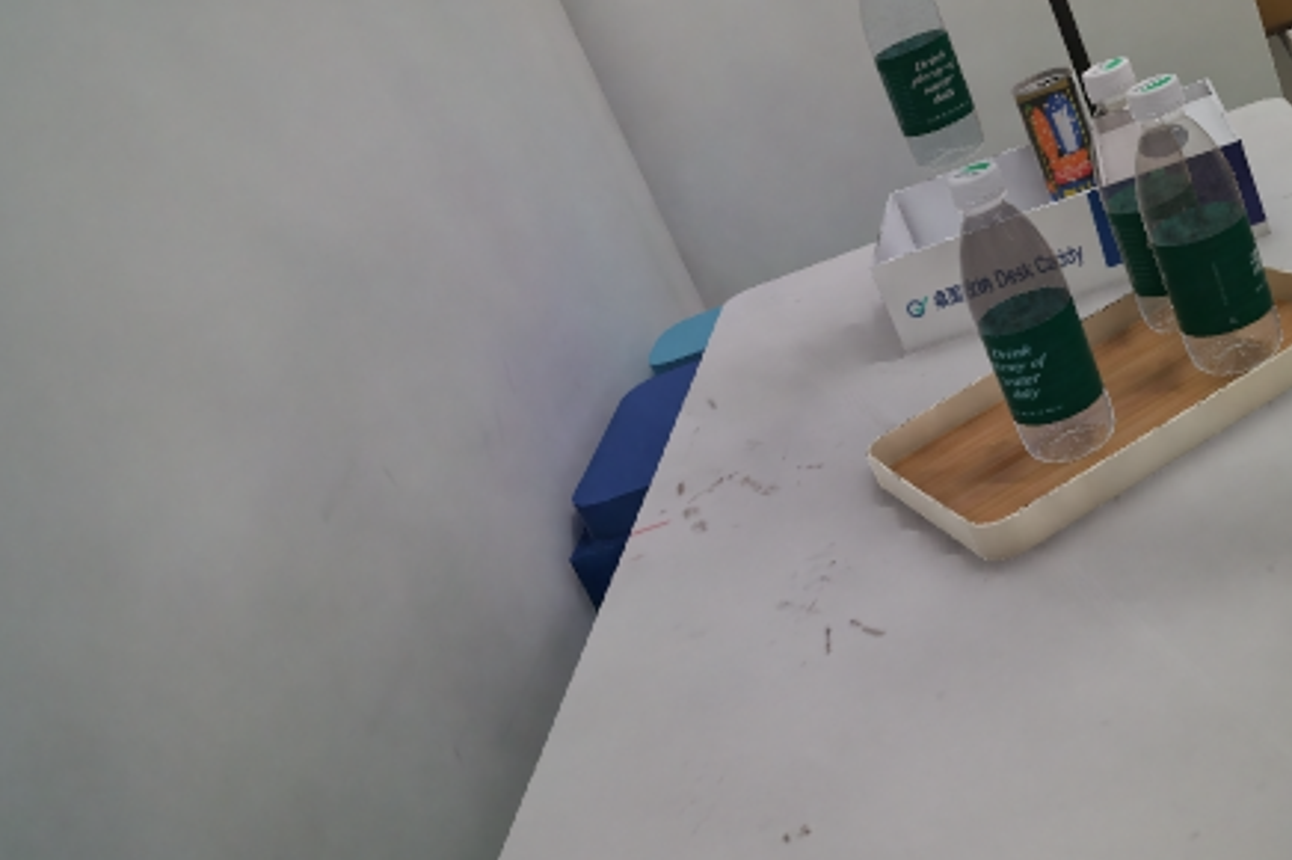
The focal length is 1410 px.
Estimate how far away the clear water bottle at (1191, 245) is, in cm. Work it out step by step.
Physical size ≈ 5.9 cm
Opposite edges: (1156, 257), (1250, 225)
Size in pixels = sqrt((1250 - 1156)^2 + (257 - 225)^2) = 99 px
Depth = focal length * physical size / size in pixels = 1410 * 5.9 / 99 = 84.0 cm
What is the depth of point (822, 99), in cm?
179.6
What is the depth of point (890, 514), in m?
0.914
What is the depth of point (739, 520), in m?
0.996
